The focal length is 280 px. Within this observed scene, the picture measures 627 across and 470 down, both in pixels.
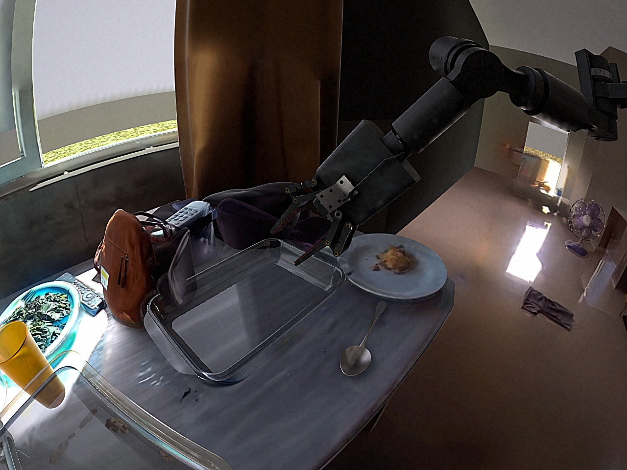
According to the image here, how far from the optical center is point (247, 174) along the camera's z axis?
747 millimetres

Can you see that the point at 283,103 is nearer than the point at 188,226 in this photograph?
No

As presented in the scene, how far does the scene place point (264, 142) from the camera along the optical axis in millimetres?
690

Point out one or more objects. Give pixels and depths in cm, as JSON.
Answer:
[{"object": "dark floor cloth", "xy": [553, 312], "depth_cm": 131.4}, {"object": "small brown bag", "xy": [134, 286], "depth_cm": 35.5}, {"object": "clear glass baking dish", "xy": [216, 332], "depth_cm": 37.6}]

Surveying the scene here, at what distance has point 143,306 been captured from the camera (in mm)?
353

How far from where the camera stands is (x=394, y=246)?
59.3 cm

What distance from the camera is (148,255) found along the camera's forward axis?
35.3cm

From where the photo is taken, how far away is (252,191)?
597 mm

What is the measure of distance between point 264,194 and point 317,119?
33.3 cm

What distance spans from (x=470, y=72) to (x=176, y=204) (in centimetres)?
57.7

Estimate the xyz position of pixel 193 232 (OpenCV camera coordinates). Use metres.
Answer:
(-0.216, -0.004, 0.465)

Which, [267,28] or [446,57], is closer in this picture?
[446,57]

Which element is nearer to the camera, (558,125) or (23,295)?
(558,125)

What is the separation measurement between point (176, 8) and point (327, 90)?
0.48 meters

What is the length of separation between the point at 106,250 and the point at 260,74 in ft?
1.75

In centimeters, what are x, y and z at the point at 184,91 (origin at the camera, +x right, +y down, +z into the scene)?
(-31.2, -34.7, 55.2)

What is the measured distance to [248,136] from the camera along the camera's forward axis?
0.70 metres

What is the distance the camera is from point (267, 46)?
56.3cm
